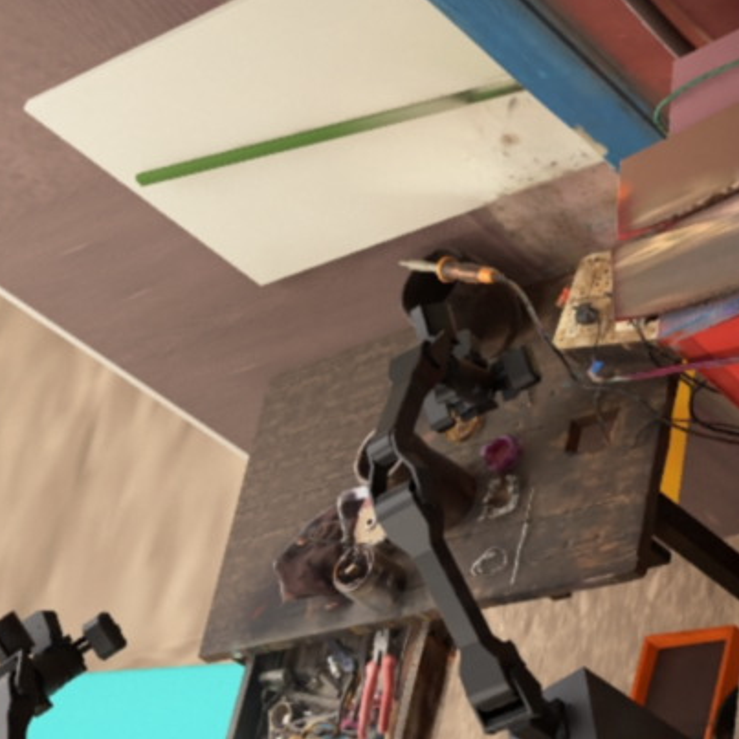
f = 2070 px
For this image, is the flat brown box at pixel (699, 156) less than 1 m away from the camera? Yes or no?
Answer:
no
Which one is more distant from the lens: point (545, 730) or point (365, 662)?
Answer:
My answer is point (365, 662).
Is point (574, 721) nearer the camera than point (362, 494), or is it the reverse?
Answer:
Point (574, 721) sits closer.
